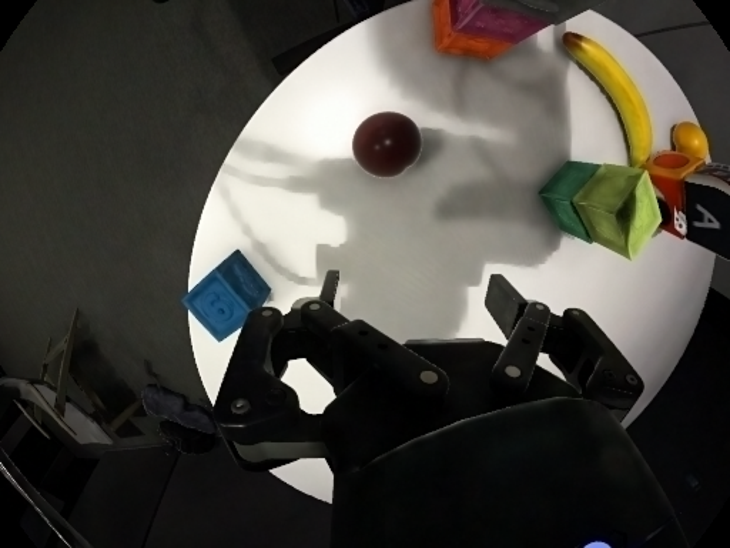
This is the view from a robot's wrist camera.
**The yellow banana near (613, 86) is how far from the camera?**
around 0.181 m

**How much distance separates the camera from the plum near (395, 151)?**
around 0.192 m

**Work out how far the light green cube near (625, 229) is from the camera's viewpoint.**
around 0.160 m

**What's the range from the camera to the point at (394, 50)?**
around 0.201 m

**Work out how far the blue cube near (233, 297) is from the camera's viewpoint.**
around 0.233 m

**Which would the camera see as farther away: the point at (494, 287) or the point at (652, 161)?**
the point at (652, 161)

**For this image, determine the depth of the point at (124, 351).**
around 1.244 m

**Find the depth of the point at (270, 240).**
around 0.266 m

